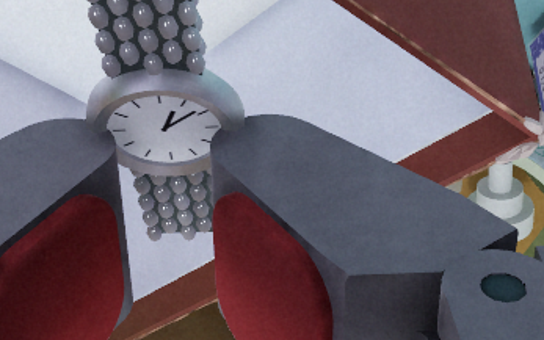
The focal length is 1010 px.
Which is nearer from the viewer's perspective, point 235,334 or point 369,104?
point 235,334

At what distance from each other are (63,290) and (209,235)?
168mm

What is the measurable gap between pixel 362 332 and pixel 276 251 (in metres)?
0.017

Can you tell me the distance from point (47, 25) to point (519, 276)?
25.9 centimetres

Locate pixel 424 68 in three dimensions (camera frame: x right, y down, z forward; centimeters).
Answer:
(4.2, -2.8, 28.1)

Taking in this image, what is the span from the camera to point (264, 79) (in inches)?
13.28

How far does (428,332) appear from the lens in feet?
0.476

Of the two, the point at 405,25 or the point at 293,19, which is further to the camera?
the point at 293,19

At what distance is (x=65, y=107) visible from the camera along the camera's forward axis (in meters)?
0.388

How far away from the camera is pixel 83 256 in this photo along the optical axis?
161mm

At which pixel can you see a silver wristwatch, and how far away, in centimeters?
(130, 19), 15.3 centimeters

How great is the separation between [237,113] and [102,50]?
2.6 centimetres

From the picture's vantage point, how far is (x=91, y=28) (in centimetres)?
36.1

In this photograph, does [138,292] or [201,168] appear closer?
[201,168]

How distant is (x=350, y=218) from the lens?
150 millimetres

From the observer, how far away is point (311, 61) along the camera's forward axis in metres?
0.321

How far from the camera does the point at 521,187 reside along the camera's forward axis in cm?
35.9

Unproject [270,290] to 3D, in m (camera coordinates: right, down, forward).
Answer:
(0.000, 0.018, 0.155)
